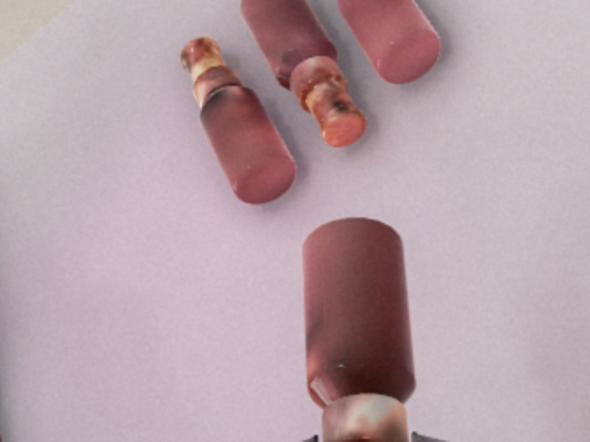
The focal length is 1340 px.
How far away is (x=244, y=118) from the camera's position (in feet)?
1.222

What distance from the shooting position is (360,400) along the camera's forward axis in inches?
8.80

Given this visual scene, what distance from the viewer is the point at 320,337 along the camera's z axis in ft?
0.756

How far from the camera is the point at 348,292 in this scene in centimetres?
23.2

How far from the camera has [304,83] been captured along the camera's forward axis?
36.5 centimetres

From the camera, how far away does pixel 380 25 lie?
35.3cm

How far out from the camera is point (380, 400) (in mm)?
224

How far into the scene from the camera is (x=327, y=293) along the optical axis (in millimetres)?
233

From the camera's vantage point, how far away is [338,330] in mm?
229
